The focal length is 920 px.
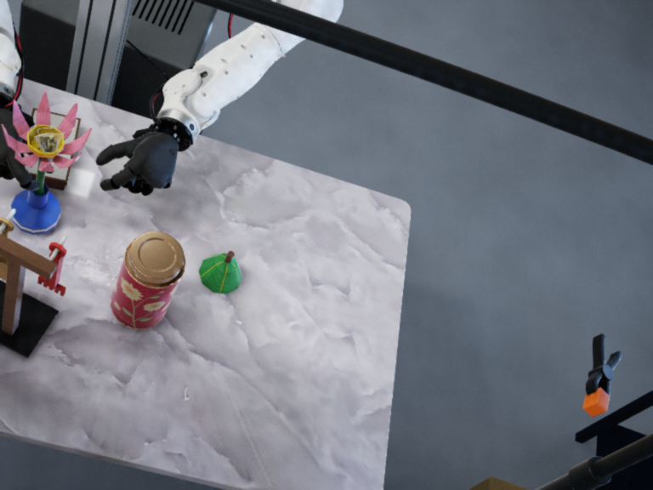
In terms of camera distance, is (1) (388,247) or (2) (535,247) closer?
(1) (388,247)

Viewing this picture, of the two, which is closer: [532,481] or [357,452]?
[357,452]

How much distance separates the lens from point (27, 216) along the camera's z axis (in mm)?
1645

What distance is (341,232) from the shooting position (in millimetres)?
1908

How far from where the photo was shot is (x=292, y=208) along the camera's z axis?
1.896 m

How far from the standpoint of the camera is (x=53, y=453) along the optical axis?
2.227 m

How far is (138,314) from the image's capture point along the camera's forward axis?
1.602 metres

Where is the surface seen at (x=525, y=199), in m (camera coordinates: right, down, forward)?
(0.681, -0.156, 3.153)

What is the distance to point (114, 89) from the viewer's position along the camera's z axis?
2.202 meters

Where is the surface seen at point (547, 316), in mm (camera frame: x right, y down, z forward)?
(709, 227, 2941)

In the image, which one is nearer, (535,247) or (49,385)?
(49,385)

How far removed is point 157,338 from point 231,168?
415mm

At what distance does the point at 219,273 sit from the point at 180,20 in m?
0.743

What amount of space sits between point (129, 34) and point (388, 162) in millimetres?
1160

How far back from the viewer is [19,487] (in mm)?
2164

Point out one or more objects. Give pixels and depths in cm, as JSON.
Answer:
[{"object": "stand", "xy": [30, 312], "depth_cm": 159.4}, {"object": "red floral canister", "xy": [147, 301], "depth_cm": 155.9}, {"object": "gold round lid", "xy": [167, 260], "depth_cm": 152.2}, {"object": "vase", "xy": [29, 214], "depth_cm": 164.4}, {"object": "flower", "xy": [43, 111], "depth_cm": 152.0}, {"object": "green cone", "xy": [221, 274], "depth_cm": 171.8}]

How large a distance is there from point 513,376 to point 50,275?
177.4 centimetres

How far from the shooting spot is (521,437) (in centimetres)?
268.9
